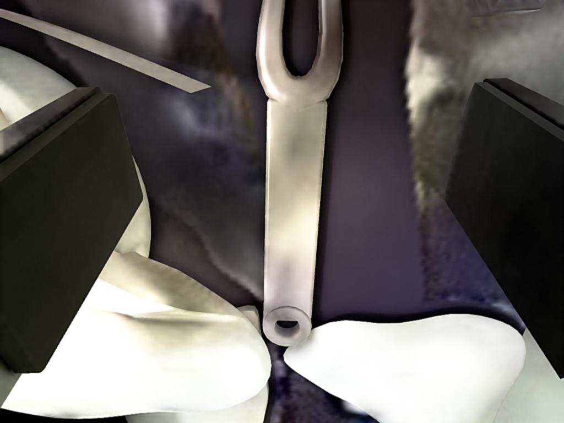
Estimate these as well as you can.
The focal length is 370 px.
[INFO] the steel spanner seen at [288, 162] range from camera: 126 millimetres
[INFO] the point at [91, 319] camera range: 112 millimetres
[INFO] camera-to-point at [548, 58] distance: 118 millimetres
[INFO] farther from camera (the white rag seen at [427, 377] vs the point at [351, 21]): The white rag seen at [427, 377]
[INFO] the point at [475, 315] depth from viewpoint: 149 millimetres
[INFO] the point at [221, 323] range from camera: 135 millimetres
